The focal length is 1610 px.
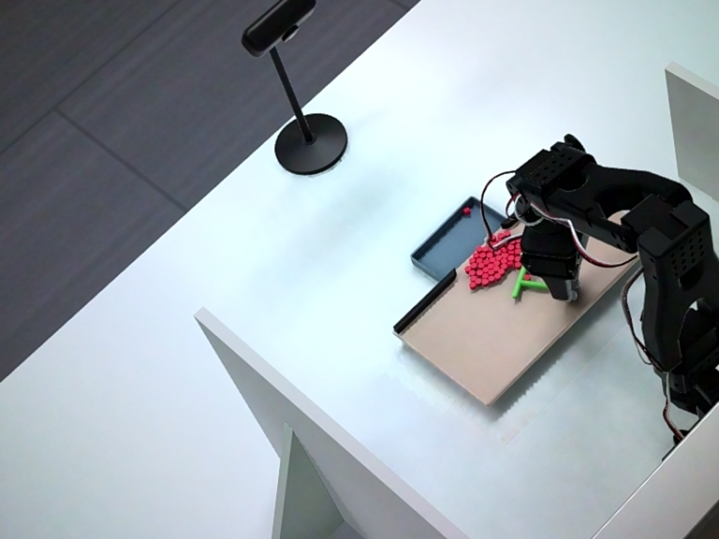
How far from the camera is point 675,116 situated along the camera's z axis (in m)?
1.350

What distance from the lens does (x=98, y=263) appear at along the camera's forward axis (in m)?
2.478

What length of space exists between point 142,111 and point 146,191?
6.62 inches

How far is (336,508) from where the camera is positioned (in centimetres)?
129.2

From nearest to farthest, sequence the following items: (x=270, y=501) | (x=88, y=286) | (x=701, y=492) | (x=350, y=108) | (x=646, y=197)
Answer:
(x=701, y=492), (x=646, y=197), (x=270, y=501), (x=350, y=108), (x=88, y=286)

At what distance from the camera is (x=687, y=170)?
1.404 m

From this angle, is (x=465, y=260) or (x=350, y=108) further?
(x=350, y=108)

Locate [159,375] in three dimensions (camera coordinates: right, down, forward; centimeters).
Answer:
(-17.8, 9.5, 143.5)

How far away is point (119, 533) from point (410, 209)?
1.287 feet

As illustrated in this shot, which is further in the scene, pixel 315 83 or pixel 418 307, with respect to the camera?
pixel 315 83

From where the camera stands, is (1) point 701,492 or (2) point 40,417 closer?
(1) point 701,492

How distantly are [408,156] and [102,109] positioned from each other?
4.114 ft

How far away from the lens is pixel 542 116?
1500mm

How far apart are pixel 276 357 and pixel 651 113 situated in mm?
409

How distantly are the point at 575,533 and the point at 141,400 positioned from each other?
1.338 feet

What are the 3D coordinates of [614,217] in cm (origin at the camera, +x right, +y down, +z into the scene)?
(22.2, -4.5, 139.7)

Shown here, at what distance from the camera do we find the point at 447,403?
1.352 metres

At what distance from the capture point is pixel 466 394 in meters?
1.353

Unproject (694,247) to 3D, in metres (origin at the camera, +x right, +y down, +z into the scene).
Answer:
(0.228, -0.015, 1.094)

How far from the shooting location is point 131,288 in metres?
1.498

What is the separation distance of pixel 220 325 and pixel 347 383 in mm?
257

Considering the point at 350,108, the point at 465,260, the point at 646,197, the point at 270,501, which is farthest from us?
the point at 350,108

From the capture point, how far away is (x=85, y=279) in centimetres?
246.6
